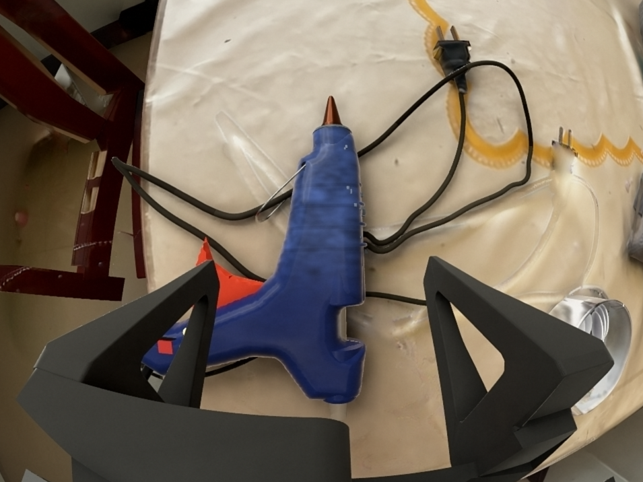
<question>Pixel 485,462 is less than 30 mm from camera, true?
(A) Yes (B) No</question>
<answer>(B) No</answer>
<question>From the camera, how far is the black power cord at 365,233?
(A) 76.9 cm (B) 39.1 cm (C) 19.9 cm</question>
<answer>(C) 19.9 cm</answer>
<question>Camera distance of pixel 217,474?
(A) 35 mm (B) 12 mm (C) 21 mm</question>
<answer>(A) 35 mm</answer>
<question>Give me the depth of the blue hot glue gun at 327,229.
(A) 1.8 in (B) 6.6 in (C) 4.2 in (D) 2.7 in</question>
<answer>(B) 6.6 in</answer>
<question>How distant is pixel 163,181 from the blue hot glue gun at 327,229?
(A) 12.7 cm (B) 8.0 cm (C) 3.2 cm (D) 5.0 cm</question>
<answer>(A) 12.7 cm</answer>
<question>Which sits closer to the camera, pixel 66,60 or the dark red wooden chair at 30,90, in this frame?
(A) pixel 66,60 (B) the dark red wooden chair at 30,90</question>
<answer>(B) the dark red wooden chair at 30,90</answer>
